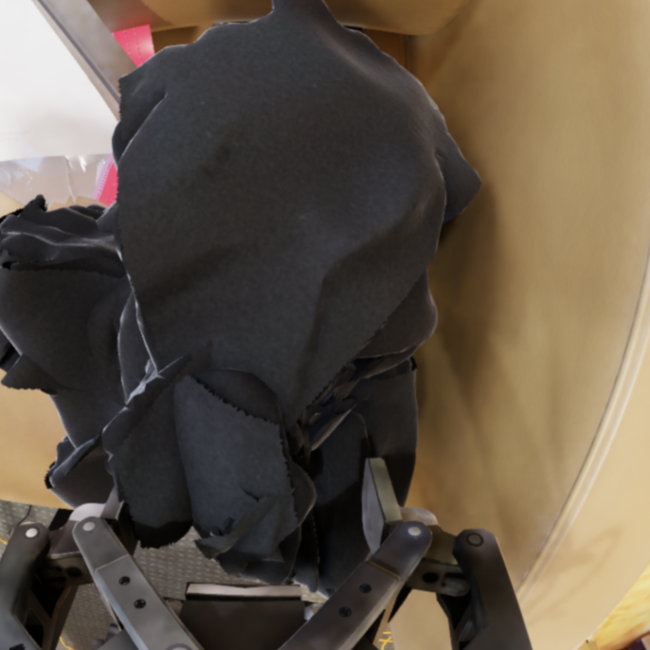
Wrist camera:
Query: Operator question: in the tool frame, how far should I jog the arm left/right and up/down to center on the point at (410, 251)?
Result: Shift 5.9 cm right and 8.5 cm up.
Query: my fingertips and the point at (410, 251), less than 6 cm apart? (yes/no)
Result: no
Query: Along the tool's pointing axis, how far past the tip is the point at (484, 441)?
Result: The point at (484, 441) is 2.9 cm ahead.
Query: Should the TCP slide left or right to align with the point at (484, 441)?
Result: Confirmed: right.
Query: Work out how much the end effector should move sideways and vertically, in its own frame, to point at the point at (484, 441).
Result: The gripper should go 12.2 cm right and 1.4 cm down.
